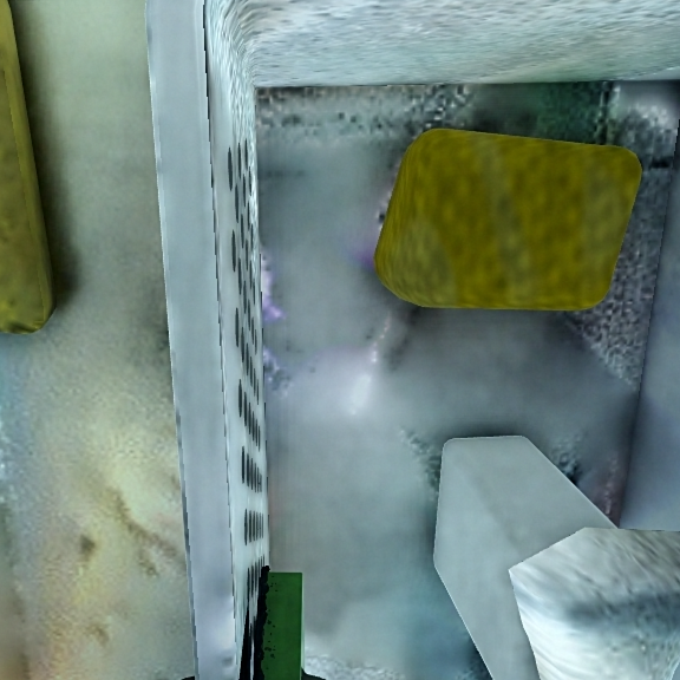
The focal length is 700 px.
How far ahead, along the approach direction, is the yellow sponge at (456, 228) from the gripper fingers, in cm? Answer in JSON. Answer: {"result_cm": 6.1}
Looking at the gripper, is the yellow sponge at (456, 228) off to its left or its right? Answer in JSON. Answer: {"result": "right"}
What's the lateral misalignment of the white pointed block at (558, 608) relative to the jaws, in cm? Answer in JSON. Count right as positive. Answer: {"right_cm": 6.8}
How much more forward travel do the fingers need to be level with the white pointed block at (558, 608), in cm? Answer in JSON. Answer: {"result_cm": 0.8}
